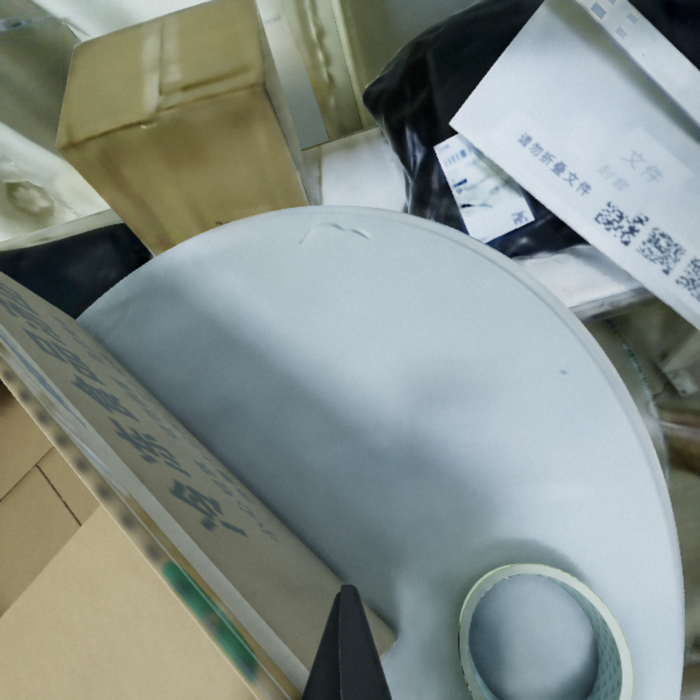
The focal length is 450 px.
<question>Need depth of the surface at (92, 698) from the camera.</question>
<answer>16.0 centimeters</answer>
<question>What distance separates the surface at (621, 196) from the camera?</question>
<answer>50.7 centimeters</answer>
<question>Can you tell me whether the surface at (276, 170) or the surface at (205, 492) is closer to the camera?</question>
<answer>the surface at (205, 492)</answer>
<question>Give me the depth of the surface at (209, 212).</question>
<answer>58.4 centimeters</answer>
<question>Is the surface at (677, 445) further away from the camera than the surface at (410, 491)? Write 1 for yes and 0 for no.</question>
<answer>1</answer>
